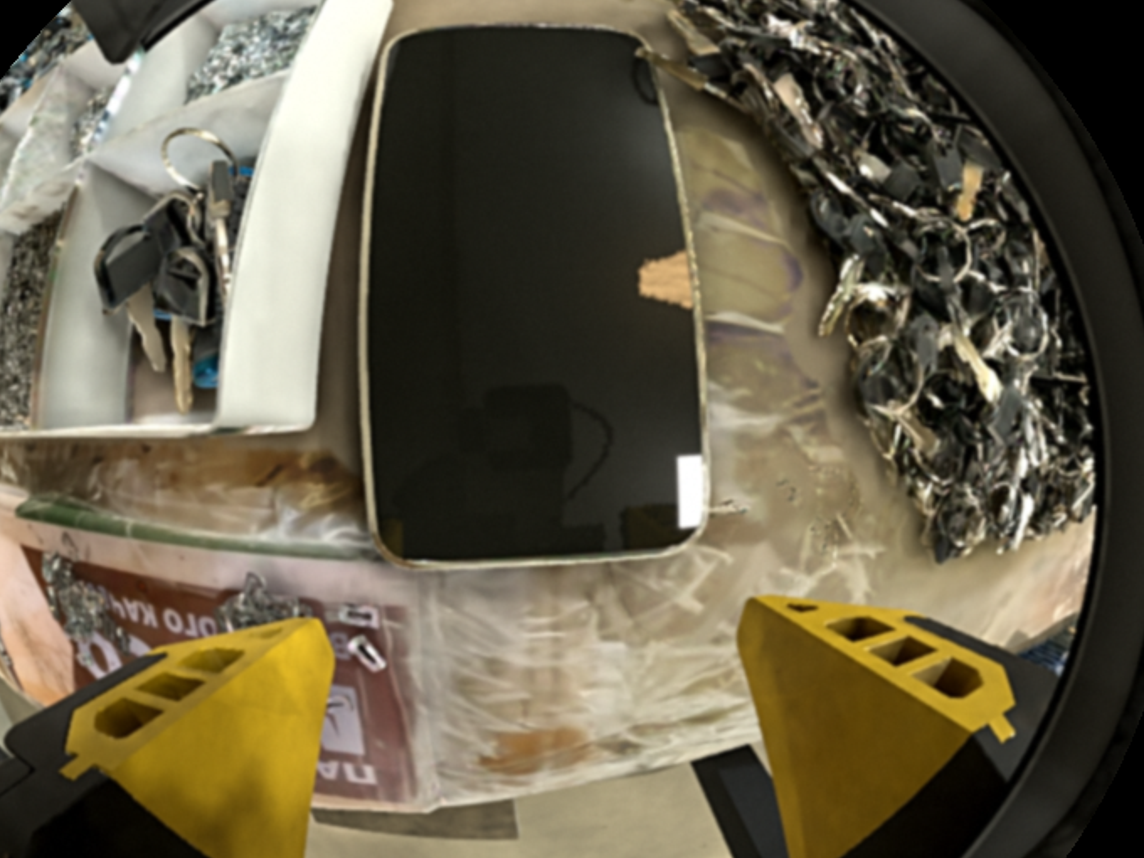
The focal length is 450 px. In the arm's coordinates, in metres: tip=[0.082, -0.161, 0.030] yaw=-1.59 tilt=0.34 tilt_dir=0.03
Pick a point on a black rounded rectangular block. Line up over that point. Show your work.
Black rounded rectangular block: at (547, 322)
Where the gripper would land: (534, 582)
Error right in the picture ≈ 0.007 m
Error up in the picture ≈ 0.069 m
Picture right, in the arm's axes = (cos(yaw), sin(yaw)) = (cos(-1.59), sin(-1.59)) = (-0.019, -1.000)
Picture up, in the arm's axes = (-sin(yaw), cos(yaw)) = (1.000, -0.019)
Move = error right · picture right + error up · picture up = 0.007 · (-0.019, -1.000) + 0.069 · (1.000, -0.019) = (0.069, -0.008) m
New position = tip + move = (0.082, -0.161) + (0.069, -0.008) = (0.151, -0.169) m
Length of the move = √(0.069² + (-0.008)²) = 0.069 m
Lined up before moving (within 0.02 m)? 0.069 ≥ 0.02, so no
